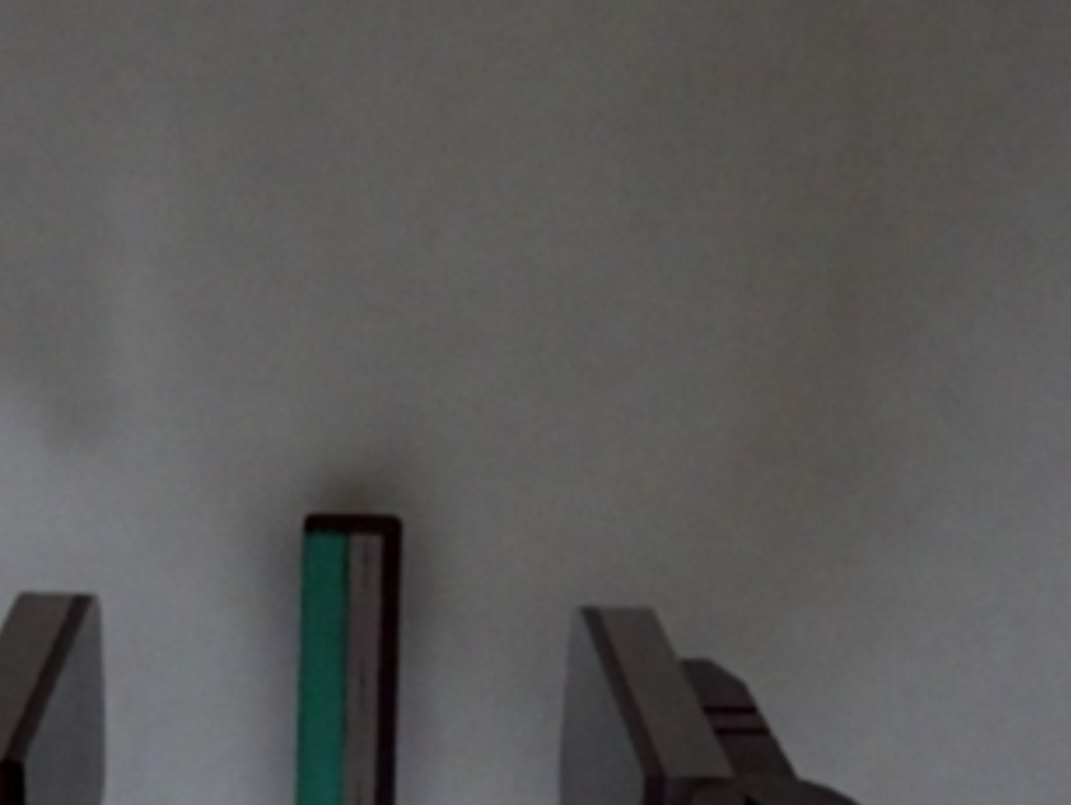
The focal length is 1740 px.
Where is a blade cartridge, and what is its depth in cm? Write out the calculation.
Position in the image: (337, 691)
Opposite edges: (297, 686), (398, 688)
Size in the image = √((398 - 297)² + (688 - 686)²) = 101 px
Physical size ≈ 1.1 cm
Depth = focal length × physical size / size in the image = 1740 × 1.1 / 101 = 19.0 cm
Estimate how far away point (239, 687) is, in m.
0.20
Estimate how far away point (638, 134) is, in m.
0.20
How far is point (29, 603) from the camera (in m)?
0.15
